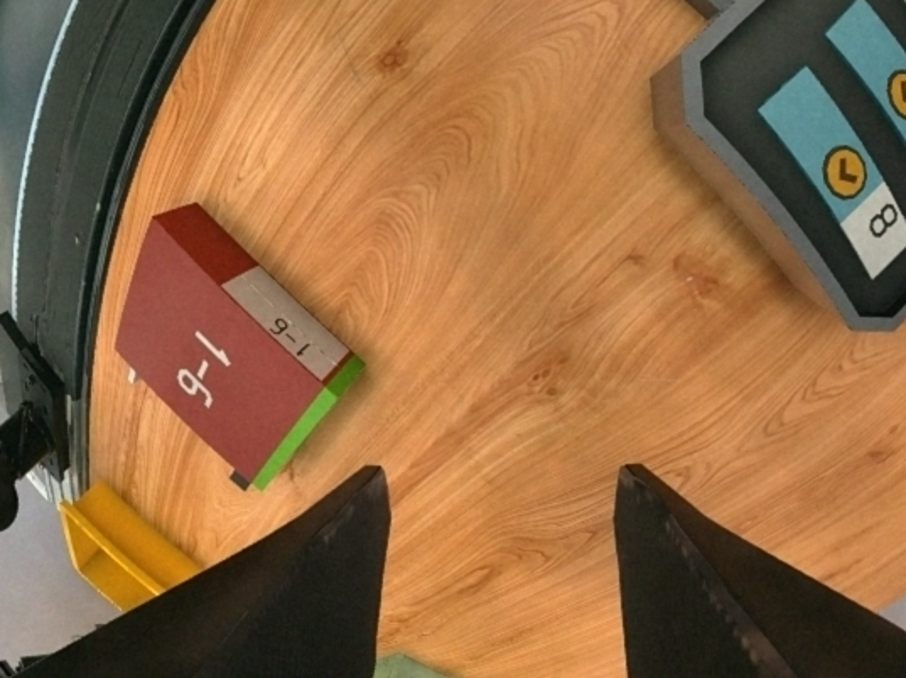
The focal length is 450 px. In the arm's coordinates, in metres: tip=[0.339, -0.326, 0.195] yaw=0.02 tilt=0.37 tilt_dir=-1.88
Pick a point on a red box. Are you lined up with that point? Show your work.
Red box: at (174, 341)
Going straight down, the gripper lands at: (544, 302)
Error right in the image ~ -0.198 m
Error up in the image ~ -0.007 m
Image right, in the arm's axes = (cos(yaw), sin(yaw)) = (cos(0.02), sin(0.02)) = (1.000, 0.020)
Image up, in the arm's axes = (-sin(yaw), cos(yaw)) = (-0.020, 1.000)
Move = error right * image right + error up * image up = -0.198 * (1.000, 0.020) + (-0.007) * (-0.020, 1.000) = (-0.198, -0.011) m
Goal = tip + move = (0.339, -0.326) + (-0.198, -0.011) = (0.141, -0.337) m
Length of the move = sqrt((-0.198)**2 + (-0.011)**2) = 0.198 m
Lined up (within 0.02 m)? 0.198 >= 0.02, so no
